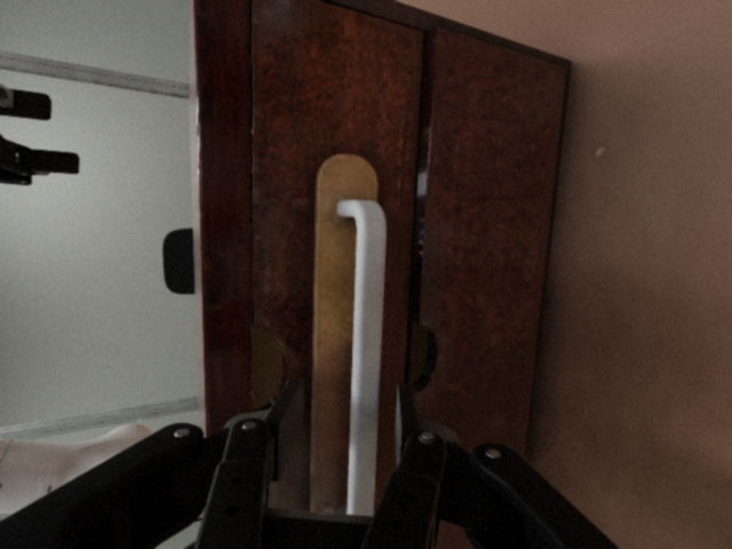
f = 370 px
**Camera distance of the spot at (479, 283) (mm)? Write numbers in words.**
Two hundred seven millimetres.

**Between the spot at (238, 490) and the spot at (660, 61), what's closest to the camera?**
The spot at (238, 490).

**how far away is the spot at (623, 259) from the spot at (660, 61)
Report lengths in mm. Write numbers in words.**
Ninety-nine millimetres.

